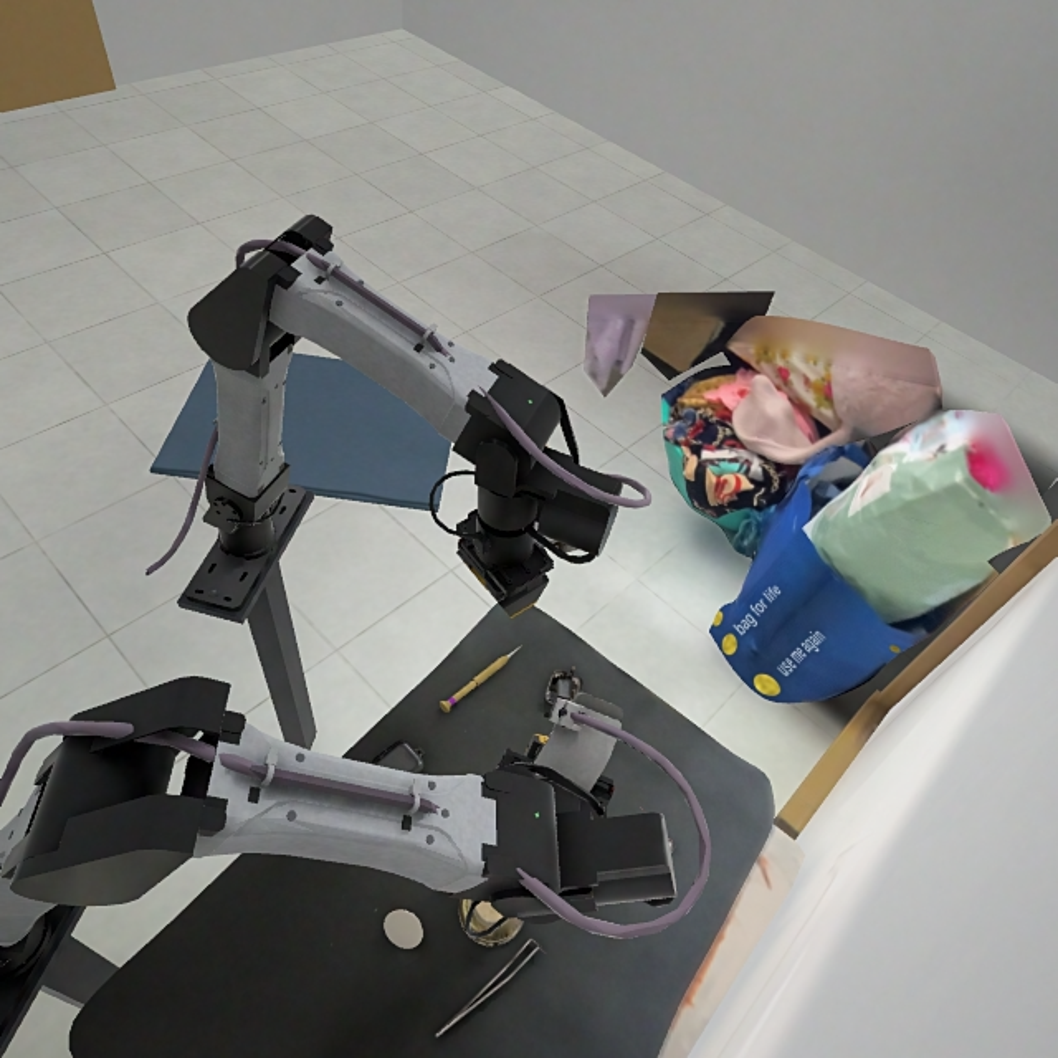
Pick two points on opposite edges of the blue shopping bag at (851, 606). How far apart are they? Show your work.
Real size ≈ 39.6 cm
Opposite edges: (768, 520), (897, 654)
Apparent size = sqrt((897 - 768)^2 + (654 - 520)^2) = 186 px
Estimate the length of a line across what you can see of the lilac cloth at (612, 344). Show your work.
Real size ≈ 16.5 cm
Opposite edges: (585, 342), (639, 346)
Apparent size = sqrt((639 - 585)^2 + (346 - 342)^2) = 54 px
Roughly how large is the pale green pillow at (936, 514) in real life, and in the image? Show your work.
Real size ≈ 23.6 cm
Opposite edges: (899, 433), (957, 560)
Apparent size = sqrt((957 - 899)^2 + (560 - 433)^2) = 140 px
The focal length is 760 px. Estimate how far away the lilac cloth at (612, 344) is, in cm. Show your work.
Distance = focal length * real size / apparent size = 760 * 16.5 / 54 = 232.2 cm
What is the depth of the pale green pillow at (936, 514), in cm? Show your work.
Distance = focal length * real size / apparent size = 760 * 23.6 / 140 = 128.1 cm
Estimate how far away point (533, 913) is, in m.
0.514
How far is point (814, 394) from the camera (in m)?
1.552
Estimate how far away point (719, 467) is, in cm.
176.0
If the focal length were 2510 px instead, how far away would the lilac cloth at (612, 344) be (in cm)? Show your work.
Distance = focal length * real size / apparent size = 2510 * 16.5 / 54 = 766.9 cm
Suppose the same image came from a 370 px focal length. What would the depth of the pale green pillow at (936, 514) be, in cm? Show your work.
Distance = focal length * real size / apparent size = 370 * 23.6 / 140 = 62.4 cm
